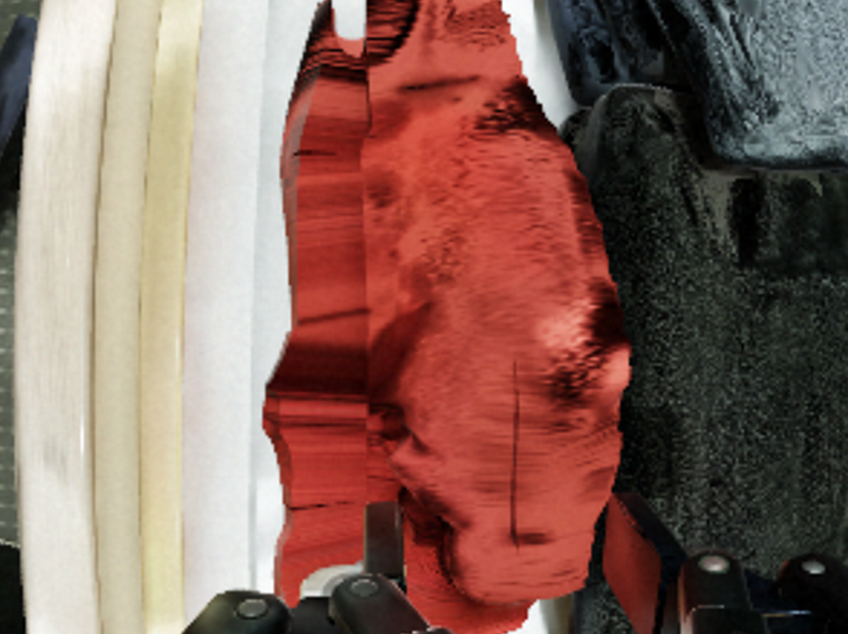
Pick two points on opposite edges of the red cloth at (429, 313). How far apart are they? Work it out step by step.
True size: about 12.2 cm
Opposite edges: (291, 304), (622, 327)
Size in pixels = sqrt((622 - 291)^2 + (327 - 304)^2) = 332 px
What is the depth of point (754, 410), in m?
0.24
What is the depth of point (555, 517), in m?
0.24
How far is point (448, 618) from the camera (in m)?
0.26
